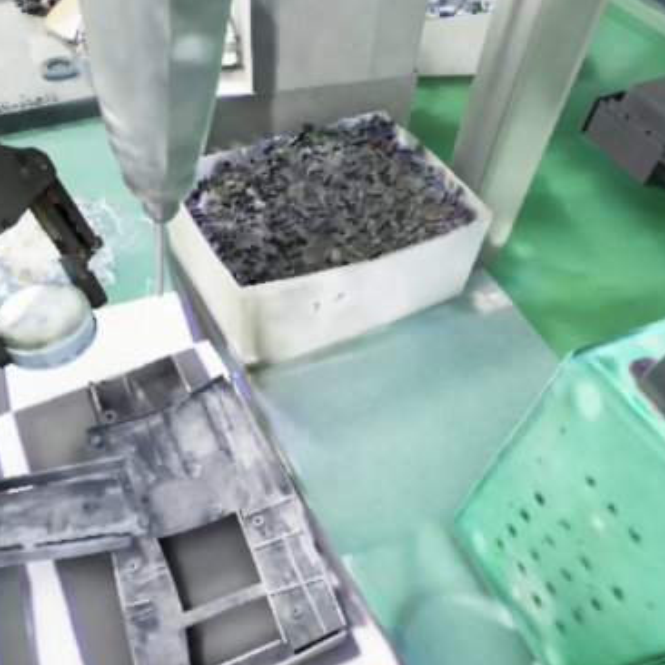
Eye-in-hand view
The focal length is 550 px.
Q: Checking: how far is the round disc at <42, 311> from the spot at pixel <44, 93>?
a) 19.1 cm
b) 41.3 cm
A: b)
Q: Roughly how much farther back than the spot at pixel <358, 295> is the spot at pixel <75, 77>?
a) 24.5 cm
b) 11.9 cm
A: a)
Q: Which lies at the greater depth: the spot at pixel <526, 102> or the spot at pixel <82, 329>?
a) the spot at pixel <82, 329>
b) the spot at pixel <526, 102>
A: b)
Q: distance camera the spot at pixel <44, 93>
a) 95.3 cm
b) 58.7 cm
A: b)
